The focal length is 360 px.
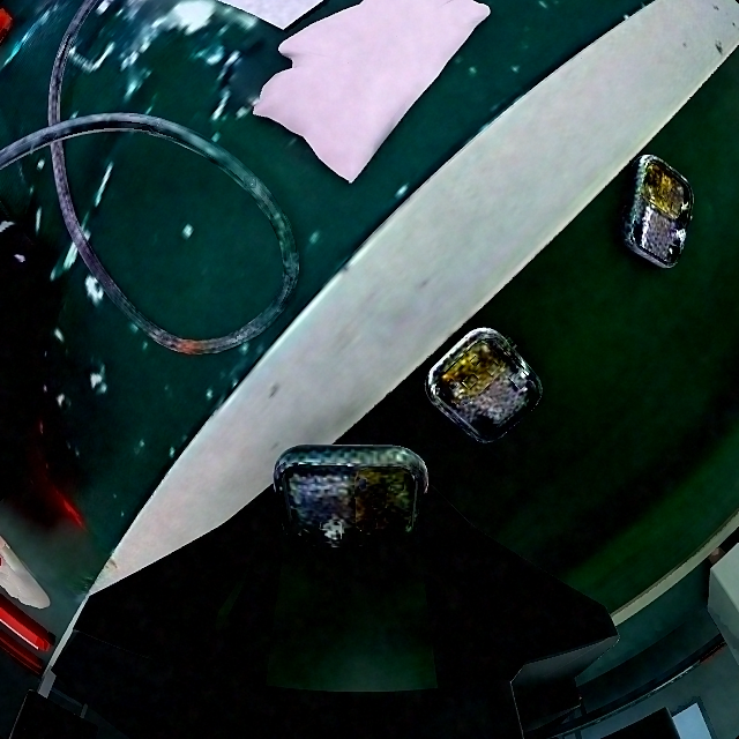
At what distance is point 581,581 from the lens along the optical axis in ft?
0.747

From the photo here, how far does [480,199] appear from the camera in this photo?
114 mm

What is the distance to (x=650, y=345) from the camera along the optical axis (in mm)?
143

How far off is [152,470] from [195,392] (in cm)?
6.3

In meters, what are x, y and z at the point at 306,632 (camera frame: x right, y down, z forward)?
(-0.053, 0.221, 0.242)

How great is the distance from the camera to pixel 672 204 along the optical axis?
4.19 inches

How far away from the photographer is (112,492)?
17.2 cm

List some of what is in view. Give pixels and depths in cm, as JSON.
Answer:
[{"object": "watch case", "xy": [305, 476], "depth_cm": 10.3}, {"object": "small paper scrap", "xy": [338, 86], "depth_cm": 9.4}, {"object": "thin hose", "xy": [244, 335], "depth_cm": 12.8}]

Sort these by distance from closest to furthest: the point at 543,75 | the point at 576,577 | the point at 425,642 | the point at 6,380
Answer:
the point at 543,75, the point at 6,380, the point at 576,577, the point at 425,642

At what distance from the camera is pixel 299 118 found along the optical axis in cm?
9.9

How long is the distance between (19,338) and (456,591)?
0.214 metres

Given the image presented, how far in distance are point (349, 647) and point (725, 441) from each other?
363 mm

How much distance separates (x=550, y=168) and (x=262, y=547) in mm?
165

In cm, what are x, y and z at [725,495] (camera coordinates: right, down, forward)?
(34.2, 12.1, 20.6)

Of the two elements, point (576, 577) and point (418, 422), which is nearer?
point (418, 422)

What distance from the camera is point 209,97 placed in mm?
96

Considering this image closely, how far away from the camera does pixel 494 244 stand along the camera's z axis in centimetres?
12.1

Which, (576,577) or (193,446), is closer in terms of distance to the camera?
(193,446)
